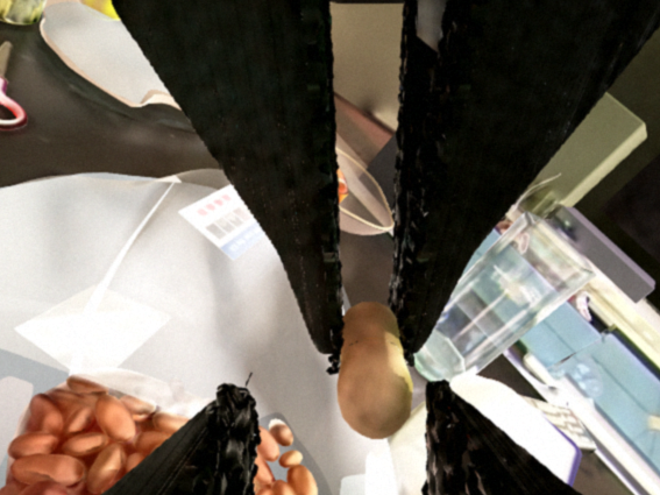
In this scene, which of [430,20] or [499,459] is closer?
[499,459]

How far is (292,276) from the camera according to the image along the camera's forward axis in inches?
3.40

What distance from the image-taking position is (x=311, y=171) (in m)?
0.070

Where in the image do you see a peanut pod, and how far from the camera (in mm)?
(362, 326), 99 mm

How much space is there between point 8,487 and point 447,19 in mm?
192

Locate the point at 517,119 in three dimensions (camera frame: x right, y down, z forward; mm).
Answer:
(22, -15, 63)

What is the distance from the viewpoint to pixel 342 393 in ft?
0.292

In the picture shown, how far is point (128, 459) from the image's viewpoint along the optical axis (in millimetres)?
196

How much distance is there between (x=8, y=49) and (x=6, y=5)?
4.9cm

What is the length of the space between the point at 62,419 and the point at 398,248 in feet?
0.513

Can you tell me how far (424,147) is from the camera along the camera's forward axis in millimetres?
79

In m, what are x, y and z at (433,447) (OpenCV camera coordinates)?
(0.015, 0.030, 0.080)

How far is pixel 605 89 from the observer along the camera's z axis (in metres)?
0.061

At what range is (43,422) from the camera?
0.627 ft

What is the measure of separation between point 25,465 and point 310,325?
0.133 m

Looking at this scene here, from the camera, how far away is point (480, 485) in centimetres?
5.6

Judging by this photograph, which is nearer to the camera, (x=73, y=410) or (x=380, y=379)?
(x=380, y=379)
